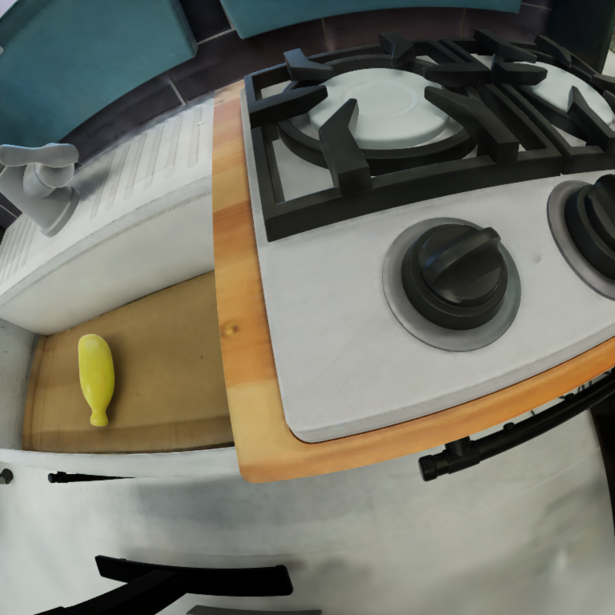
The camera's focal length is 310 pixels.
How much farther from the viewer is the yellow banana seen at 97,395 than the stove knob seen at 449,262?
127mm
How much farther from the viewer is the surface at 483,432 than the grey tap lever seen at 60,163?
400mm
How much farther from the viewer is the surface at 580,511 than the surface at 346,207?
293mm
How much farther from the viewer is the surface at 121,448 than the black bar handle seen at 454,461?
65mm
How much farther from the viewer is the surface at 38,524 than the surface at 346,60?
514mm
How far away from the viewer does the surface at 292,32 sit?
172mm
